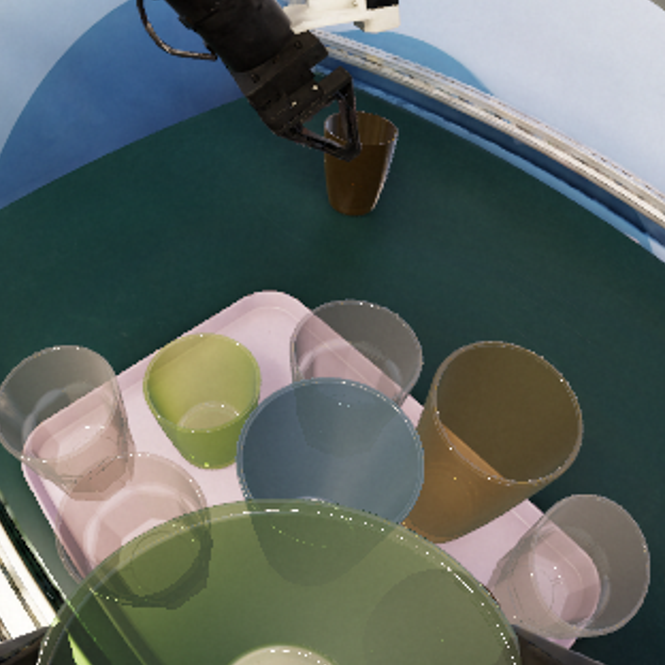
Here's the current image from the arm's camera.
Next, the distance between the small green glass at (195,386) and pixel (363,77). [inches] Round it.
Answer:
25 inches
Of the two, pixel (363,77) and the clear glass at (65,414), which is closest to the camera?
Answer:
Closer: the clear glass at (65,414)
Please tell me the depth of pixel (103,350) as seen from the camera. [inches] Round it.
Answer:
16 inches.
